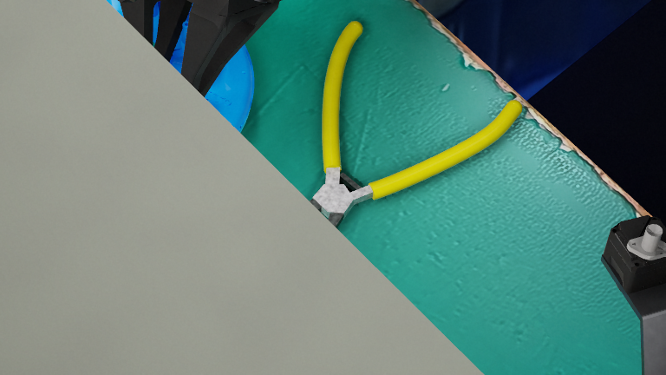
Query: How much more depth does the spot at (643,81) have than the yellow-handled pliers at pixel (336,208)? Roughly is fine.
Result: Around 0.70 m deeper.
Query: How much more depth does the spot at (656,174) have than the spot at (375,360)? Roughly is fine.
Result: Around 1.27 m deeper.
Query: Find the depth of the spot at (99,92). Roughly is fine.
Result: The depth is 0.94 m.
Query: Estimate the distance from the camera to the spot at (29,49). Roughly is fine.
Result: Close to 0.95 m.
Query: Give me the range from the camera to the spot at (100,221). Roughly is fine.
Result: I'd estimate 0.91 m.
